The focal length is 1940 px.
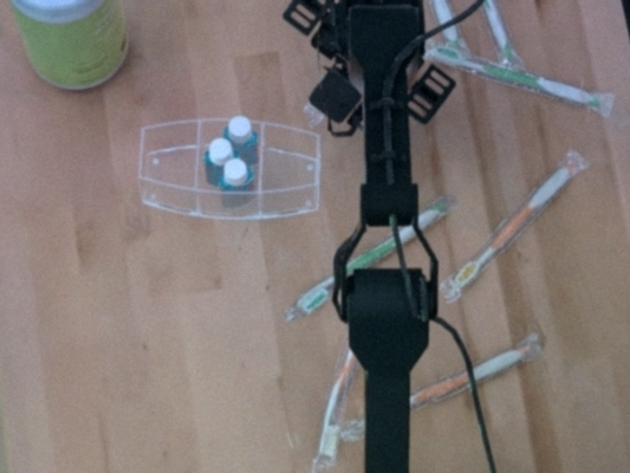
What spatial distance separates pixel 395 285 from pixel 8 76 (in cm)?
59.6

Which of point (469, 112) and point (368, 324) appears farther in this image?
point (469, 112)

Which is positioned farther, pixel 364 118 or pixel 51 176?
pixel 51 176

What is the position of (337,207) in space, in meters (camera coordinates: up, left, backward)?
(0.030, -0.023, -1.996)

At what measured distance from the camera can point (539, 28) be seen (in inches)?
81.11

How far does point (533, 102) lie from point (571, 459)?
38.1 centimetres

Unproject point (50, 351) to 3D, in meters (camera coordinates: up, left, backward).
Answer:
(-0.116, 0.266, -1.947)

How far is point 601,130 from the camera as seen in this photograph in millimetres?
2025

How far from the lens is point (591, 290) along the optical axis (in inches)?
77.61

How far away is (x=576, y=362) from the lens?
194.8 cm

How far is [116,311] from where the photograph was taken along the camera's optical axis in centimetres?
196.0

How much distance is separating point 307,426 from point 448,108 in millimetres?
371

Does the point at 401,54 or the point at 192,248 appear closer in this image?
the point at 401,54

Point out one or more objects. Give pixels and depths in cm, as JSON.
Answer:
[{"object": "green toothbrush", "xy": [313, 293], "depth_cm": 194.7}, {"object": "orange toothbrush", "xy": [510, 356], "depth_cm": 193.4}, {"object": "clear plastic divided holder", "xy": [183, 190], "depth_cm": 192.2}]

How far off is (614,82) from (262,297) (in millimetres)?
438

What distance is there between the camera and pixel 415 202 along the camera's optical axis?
5.352ft

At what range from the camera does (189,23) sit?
6.755 ft

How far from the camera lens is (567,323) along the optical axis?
6.431 feet
